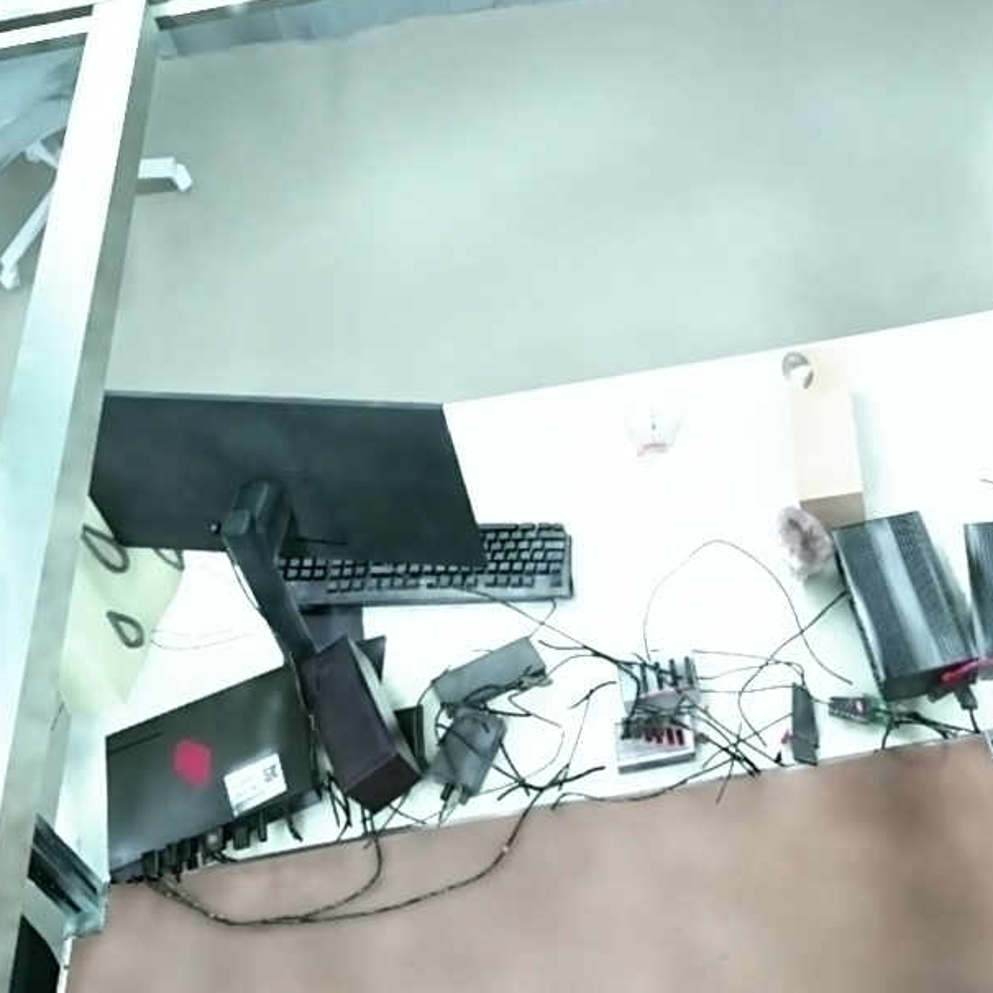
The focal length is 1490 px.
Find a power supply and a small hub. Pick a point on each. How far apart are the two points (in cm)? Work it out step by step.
Power supply: pixel (877, 565), depth ≈ 196.7 cm
Small hub: pixel (650, 750), depth ≈ 186.0 cm
Difference in the image plane ≈ 37.1 cm
Depth difference = 196.7 - 186.0 = 10.7 cm
Total distance = √(difference in the image plane² + depth difference²) = √(37.1² + 10.7²) = 38.6 cm
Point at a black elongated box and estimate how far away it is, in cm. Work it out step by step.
Location: (363, 764)
Edge pixels: (321, 742), (391, 710)
Size in the image = √((391 - 321)² + (742 - 710)²) = 77 px
Actual size ≈ 9.9 cm
Distance = focal length · actual size / size in the image = 1490 · 9.9 / 77 = 191.6 cm
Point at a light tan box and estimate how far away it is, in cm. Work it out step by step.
Location: (821, 409)
Edge pixels: (792, 444), (856, 436)
Size in the image = √((856 - 792)² + (444 - 436)²) = 64 px
Actual size ≈ 8.8 cm
Distance = focal length · actual size / size in the image = 1490 · 8.8 / 64 = 204.9 cm
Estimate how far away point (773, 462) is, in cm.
218.4
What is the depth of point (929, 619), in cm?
189.6
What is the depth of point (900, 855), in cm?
174.4
